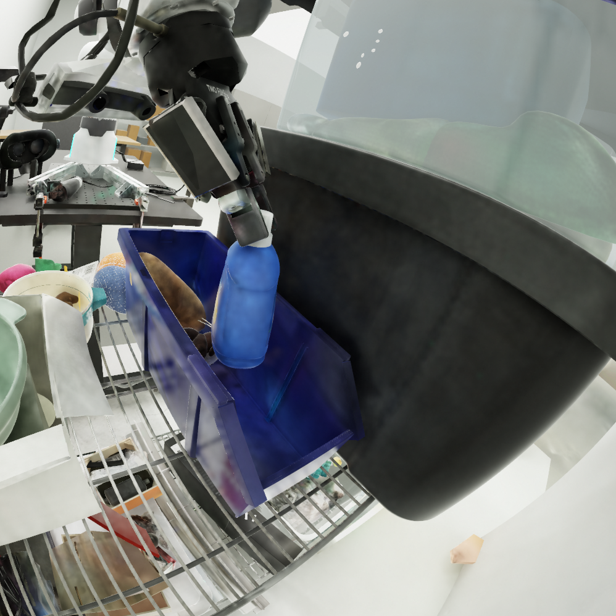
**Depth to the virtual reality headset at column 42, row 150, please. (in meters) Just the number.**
0.526

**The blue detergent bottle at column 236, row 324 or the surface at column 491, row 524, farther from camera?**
surface at column 491, row 524

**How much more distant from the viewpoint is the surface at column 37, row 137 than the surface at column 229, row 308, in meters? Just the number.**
0.272

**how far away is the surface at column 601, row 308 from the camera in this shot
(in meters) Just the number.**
0.106

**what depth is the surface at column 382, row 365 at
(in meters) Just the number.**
0.258

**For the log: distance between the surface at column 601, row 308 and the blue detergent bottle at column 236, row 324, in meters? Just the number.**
0.233

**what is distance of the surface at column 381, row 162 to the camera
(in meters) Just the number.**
0.198

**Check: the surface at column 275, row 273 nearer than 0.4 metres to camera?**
Yes.

